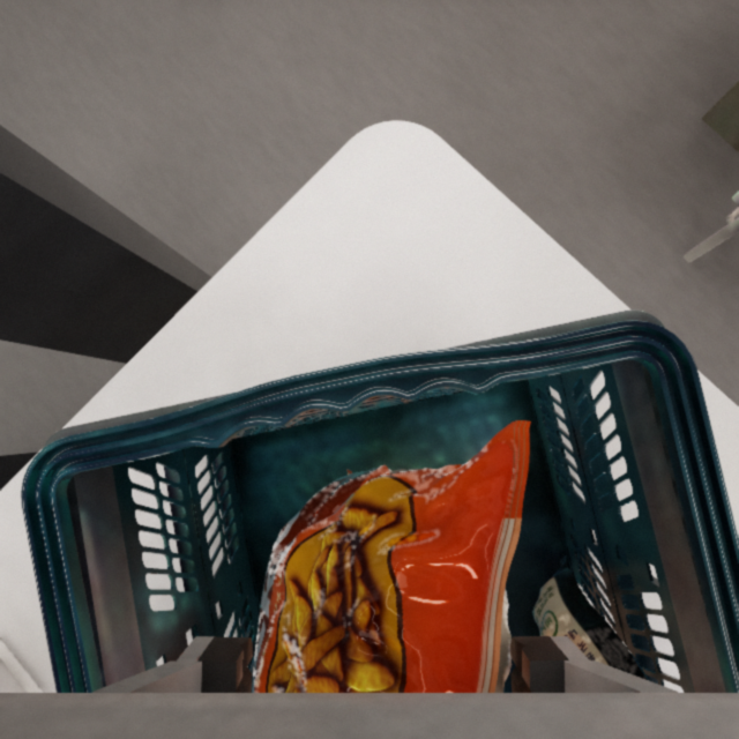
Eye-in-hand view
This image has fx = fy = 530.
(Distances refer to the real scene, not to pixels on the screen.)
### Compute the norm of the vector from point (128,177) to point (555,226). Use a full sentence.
The 3D distance between point (128,177) and point (555,226) comes to 91.6 cm.

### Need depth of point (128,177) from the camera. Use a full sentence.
The scene depth at point (128,177) is 114.9 cm.

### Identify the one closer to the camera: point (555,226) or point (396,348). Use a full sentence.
Comparing point (555,226) and point (396,348), the smaller distance from the camera belongs to point (396,348).

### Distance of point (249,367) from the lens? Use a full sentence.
As far as I can tell, point (249,367) is 32.8 cm from the camera.

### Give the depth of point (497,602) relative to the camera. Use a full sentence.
Looking through the camera, point (497,602) is about 12.5 cm away.

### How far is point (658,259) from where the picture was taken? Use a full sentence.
The distance between the camera and point (658,259) comes out to 105.5 cm.

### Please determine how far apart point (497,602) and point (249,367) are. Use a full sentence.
Measured in 3D, the distance from point (497,602) to point (249,367) is 23.5 cm.

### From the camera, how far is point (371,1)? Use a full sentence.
Point (371,1) is at a depth of 114.4 cm.

